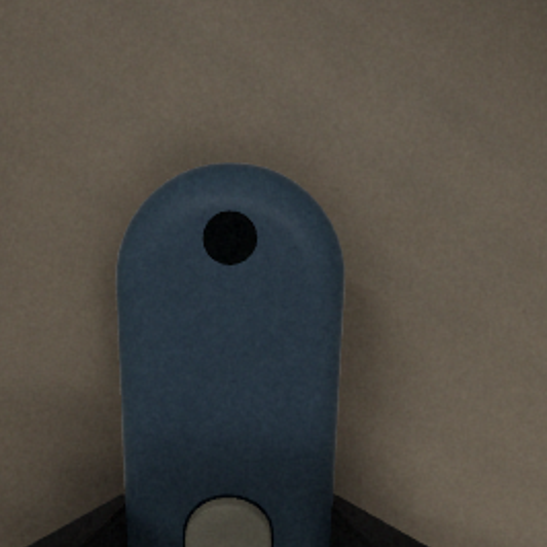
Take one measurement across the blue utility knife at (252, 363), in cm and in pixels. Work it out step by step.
Real size ~ 2.8 cm
Edges: (119, 363), (340, 363)
Size in pixels = 340 - 119 = 221 px
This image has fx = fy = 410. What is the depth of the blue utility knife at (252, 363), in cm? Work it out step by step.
Distance = focal length * real size / size in pixels = 410 * 2.8 / 221 = 5.2 cm
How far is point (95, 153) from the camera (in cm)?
7.7
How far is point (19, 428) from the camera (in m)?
0.09
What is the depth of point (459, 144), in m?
0.08
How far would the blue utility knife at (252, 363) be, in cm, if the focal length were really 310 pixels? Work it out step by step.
Distance = focal length * real size / size in pixels = 310 * 2.8 / 221 = 3.9 cm
